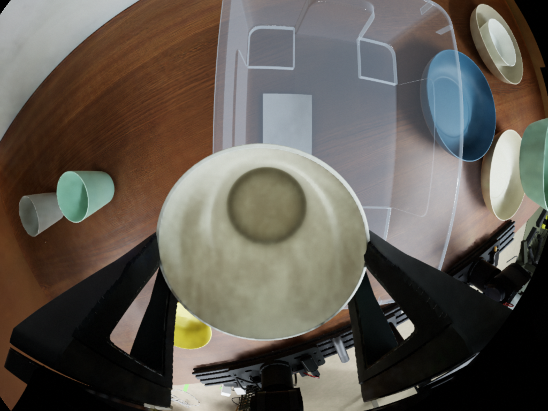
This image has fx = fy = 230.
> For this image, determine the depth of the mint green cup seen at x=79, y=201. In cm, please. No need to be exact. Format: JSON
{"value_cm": 29}
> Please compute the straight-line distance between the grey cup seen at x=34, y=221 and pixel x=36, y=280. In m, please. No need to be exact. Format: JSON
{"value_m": 0.27}
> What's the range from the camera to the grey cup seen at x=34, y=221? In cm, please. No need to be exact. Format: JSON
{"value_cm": 27}
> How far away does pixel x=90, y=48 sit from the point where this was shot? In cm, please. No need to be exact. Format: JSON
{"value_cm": 26}
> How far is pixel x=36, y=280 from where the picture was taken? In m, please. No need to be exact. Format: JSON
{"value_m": 0.36}
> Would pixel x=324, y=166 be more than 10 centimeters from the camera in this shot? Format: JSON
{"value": false}
